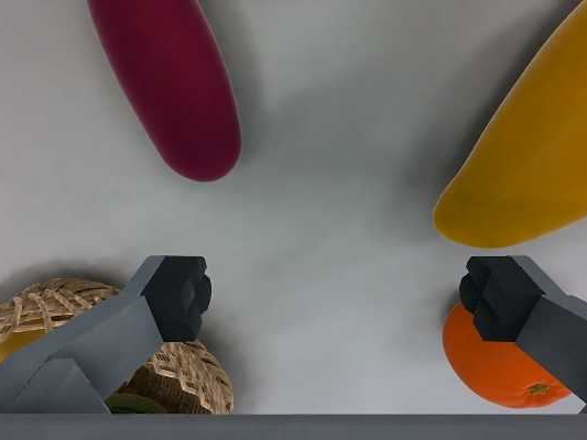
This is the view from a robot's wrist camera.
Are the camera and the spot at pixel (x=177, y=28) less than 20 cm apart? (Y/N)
Y
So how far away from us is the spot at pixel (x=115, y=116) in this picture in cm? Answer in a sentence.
The spot at pixel (x=115, y=116) lies at roughly 16.1 cm from the camera.
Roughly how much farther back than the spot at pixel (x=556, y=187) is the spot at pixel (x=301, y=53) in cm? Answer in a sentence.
From the viewpoint, the spot at pixel (x=301, y=53) is farther than the spot at pixel (x=556, y=187) by approximately 3.2 cm.
